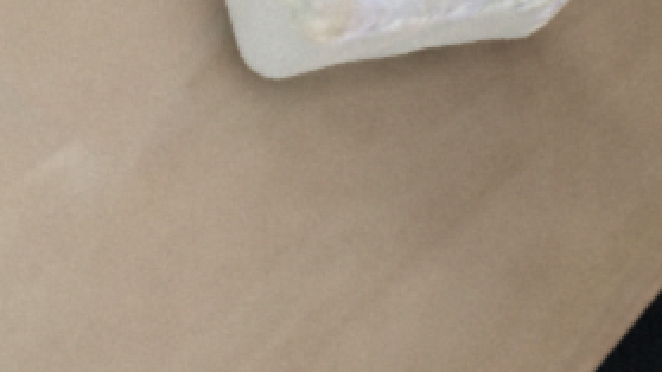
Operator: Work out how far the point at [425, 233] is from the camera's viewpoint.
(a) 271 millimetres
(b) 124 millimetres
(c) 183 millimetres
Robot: (a)
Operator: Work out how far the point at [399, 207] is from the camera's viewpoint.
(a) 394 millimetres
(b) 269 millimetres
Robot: (b)
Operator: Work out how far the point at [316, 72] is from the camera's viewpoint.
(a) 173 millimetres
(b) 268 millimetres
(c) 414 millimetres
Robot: (b)
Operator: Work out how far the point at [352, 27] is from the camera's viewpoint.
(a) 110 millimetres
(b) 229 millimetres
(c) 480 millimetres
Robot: (b)
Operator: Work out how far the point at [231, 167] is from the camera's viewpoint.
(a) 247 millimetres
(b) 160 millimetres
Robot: (a)
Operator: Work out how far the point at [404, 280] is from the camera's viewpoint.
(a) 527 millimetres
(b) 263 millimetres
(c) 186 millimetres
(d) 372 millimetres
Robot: (b)
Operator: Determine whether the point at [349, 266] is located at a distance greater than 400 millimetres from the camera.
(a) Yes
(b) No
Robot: (b)
